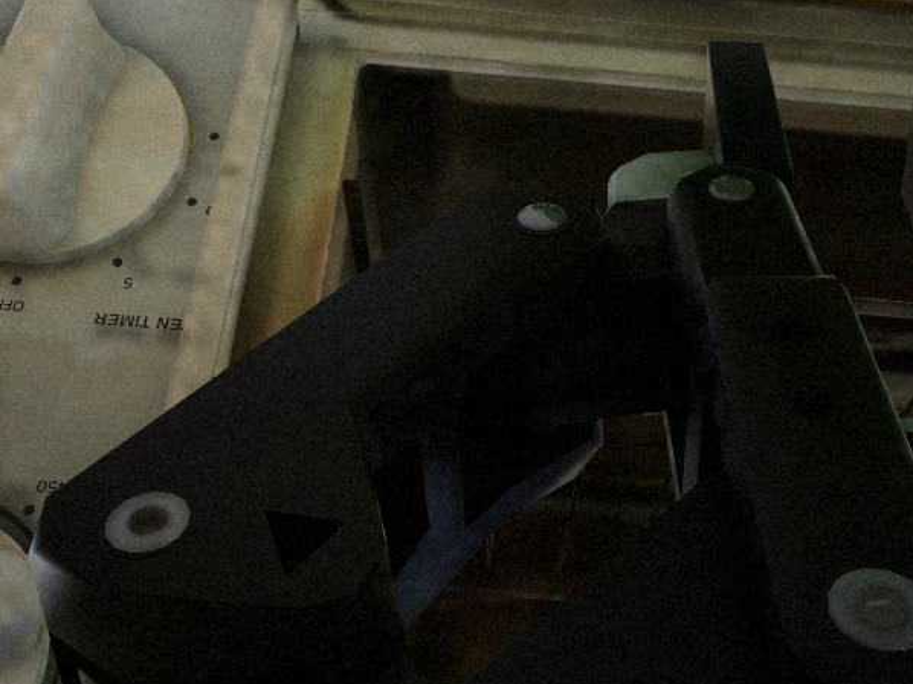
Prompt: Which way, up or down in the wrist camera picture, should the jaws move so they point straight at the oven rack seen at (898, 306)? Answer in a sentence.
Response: It has to go down to point at the oven rack seen at (898, 306).

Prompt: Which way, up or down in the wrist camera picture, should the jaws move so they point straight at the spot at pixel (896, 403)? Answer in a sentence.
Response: It has to go down to point at the spot at pixel (896, 403).

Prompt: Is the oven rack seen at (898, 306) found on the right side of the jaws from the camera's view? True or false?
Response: true

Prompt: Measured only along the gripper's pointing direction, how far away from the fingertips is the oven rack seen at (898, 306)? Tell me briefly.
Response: About 26 millimetres.

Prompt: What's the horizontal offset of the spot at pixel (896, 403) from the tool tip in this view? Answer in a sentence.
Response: It comes to 37 millimetres right.

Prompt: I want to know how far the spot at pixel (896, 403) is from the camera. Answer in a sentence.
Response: That's 305 millimetres.

